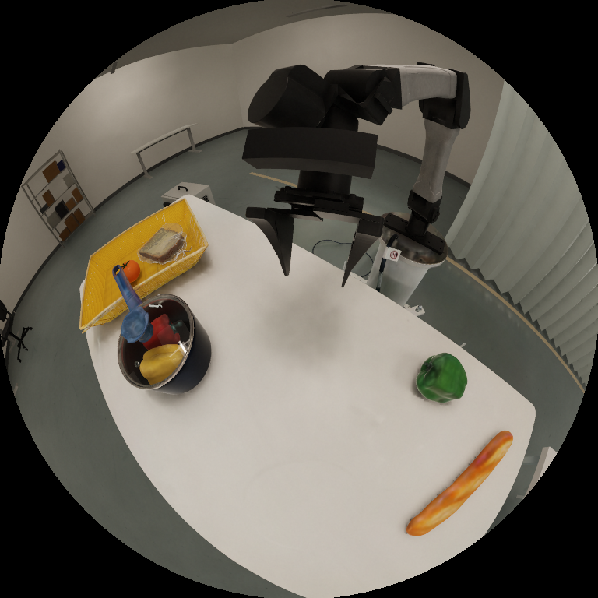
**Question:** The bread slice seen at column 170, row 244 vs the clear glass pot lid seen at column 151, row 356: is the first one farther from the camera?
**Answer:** yes

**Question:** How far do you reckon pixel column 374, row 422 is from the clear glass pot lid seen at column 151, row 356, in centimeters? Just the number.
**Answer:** 36.0

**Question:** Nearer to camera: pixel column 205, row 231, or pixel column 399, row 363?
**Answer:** pixel column 399, row 363

